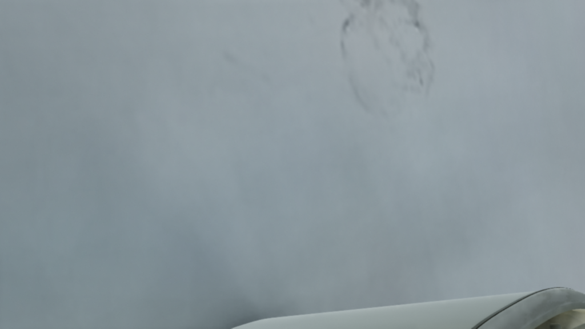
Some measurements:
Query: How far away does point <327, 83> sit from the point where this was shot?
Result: 13.7 inches.
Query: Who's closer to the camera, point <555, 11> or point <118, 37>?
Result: Point <118, 37>.
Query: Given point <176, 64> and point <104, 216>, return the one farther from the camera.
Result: Point <176, 64>.
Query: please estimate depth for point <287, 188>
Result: 12.2 inches.
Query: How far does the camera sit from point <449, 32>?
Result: 18.1 inches.
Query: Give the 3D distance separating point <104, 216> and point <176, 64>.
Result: 3.0 inches.
